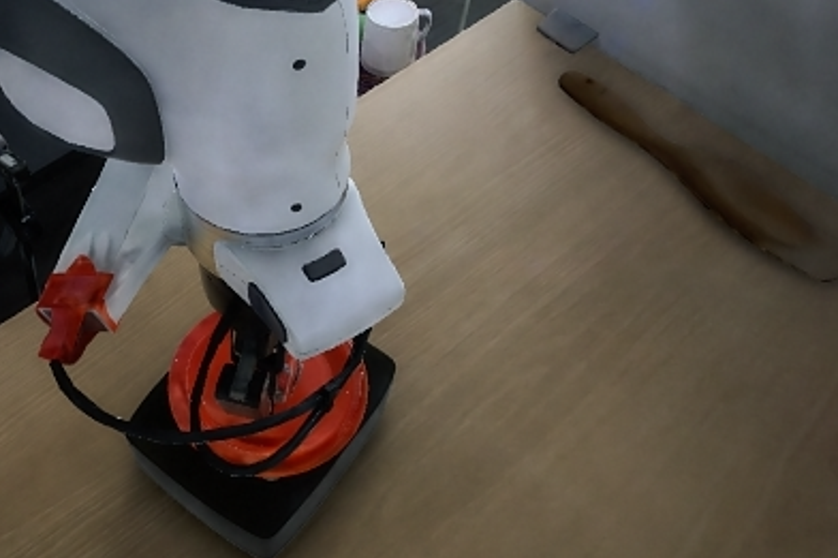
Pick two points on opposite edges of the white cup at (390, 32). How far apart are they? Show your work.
Physical span ≈ 10.2 cm
Opposite edges: (371, 72), (407, 0)
Span in the image = √((407 − 371)² + (72 − 0)²) = 80 px
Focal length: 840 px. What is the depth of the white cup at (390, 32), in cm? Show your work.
Distance = focal length × physical span / span in the image = 840 × 10.2 / 80 = 107.1 cm
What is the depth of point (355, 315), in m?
0.397
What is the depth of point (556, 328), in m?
0.741
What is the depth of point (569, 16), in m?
0.979
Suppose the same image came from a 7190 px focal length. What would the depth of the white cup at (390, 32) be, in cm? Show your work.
Distance = focal length × physical span / span in the image = 7190 × 10.2 / 80 = 916.7 cm
